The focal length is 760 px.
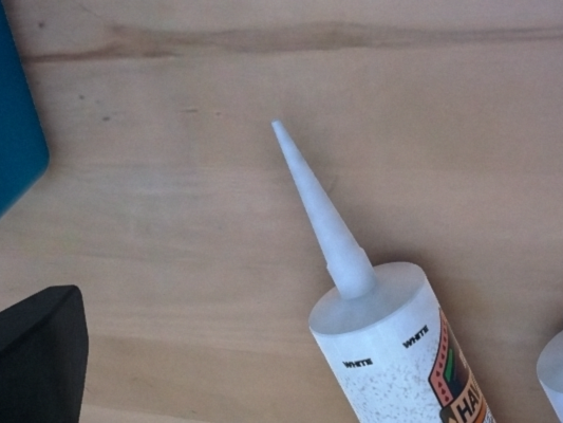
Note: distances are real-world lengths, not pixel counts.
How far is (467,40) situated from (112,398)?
0.26 meters

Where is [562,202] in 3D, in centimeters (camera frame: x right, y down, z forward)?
(10.0, -0.3, 26.9)

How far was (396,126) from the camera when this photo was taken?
10.92 inches

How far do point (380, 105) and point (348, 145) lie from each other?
0.069 ft

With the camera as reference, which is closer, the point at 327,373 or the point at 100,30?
the point at 100,30

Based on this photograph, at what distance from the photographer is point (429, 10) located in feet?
0.84

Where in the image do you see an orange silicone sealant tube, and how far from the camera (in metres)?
[383,381], 0.271 metres

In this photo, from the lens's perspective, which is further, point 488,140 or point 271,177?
point 271,177

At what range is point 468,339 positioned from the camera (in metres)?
0.31

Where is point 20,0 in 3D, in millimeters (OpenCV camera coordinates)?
(-106, -86, 307)

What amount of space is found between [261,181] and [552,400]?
13.6 centimetres

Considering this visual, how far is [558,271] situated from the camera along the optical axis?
11.09 inches

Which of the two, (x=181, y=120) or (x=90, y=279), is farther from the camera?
(x=90, y=279)

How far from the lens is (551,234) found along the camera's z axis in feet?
0.91

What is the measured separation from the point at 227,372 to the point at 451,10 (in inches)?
7.84

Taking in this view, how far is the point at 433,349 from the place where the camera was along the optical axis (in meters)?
0.27

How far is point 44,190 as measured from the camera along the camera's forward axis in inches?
13.74

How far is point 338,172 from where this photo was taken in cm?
29.4
